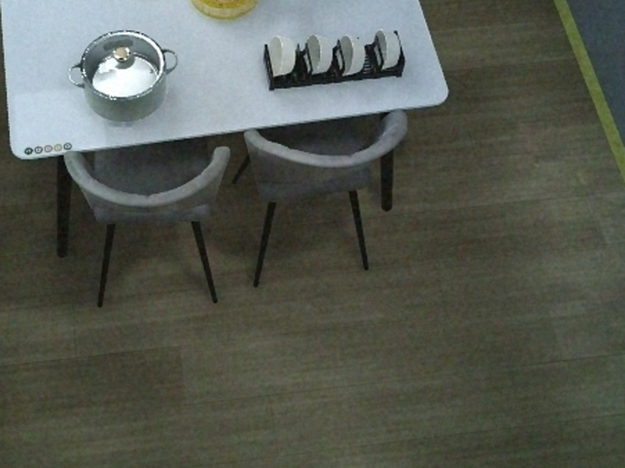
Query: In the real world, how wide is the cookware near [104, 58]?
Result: 0.8 ft
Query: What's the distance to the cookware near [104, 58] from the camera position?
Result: 9.4 ft
